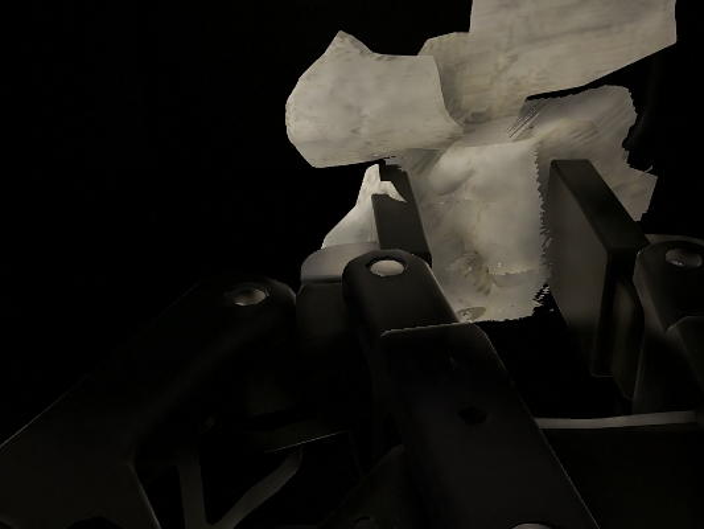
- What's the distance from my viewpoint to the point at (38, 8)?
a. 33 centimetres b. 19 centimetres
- b.
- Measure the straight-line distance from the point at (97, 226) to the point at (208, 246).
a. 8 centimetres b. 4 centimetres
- b.
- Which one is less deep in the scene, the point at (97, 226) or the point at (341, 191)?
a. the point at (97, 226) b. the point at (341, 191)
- a.
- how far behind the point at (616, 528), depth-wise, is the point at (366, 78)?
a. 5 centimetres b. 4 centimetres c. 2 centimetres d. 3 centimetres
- a.
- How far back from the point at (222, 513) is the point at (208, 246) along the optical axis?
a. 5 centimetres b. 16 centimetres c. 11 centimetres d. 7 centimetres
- b.
